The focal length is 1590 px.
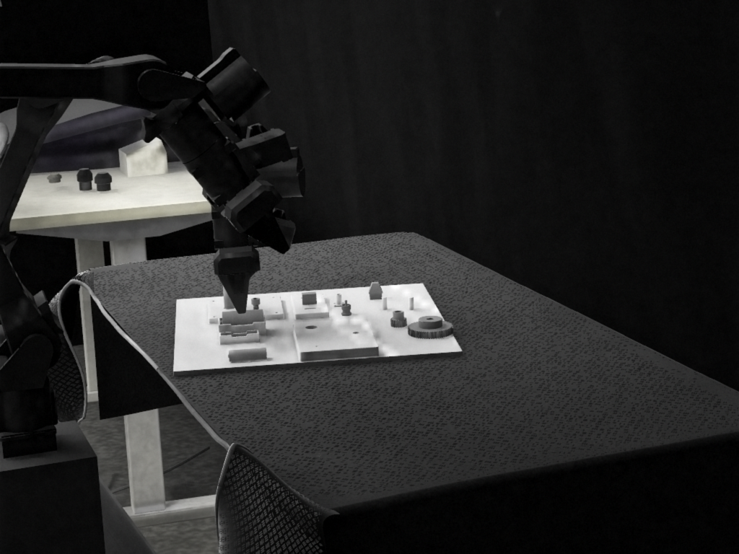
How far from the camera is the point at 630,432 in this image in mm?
1801

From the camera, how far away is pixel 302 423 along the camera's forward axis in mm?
1879

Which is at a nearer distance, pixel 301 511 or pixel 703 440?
pixel 301 511

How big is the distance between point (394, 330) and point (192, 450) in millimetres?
1991

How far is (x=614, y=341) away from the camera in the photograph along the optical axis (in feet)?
7.054

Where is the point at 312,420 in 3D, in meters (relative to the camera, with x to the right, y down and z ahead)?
(-0.067, 0.171, 1.885)

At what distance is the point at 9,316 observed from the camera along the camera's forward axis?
177.6 cm

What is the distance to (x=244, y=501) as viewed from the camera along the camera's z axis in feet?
5.452

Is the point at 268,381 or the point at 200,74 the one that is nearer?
the point at 200,74

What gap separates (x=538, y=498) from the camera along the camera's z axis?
5.560 feet

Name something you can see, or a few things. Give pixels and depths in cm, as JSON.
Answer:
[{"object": "white block", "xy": [136, 158], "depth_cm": 379.1}, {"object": "thick grey cylinder", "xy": [252, 316], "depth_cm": 222.8}, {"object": "large grey round gear", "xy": [423, 331], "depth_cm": 218.1}, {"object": "thin grey cylinder", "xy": [237, 355], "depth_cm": 210.6}]

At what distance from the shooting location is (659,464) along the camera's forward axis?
1743mm

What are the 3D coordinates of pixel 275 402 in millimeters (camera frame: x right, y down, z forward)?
(-116, 154, 1961)

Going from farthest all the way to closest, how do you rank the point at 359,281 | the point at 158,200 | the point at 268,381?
the point at 158,200
the point at 359,281
the point at 268,381

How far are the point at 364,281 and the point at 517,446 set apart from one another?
0.805 metres

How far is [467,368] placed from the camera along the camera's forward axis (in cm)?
206.0

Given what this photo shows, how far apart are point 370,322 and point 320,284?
0.270 meters

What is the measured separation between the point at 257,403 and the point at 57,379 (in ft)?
2.355
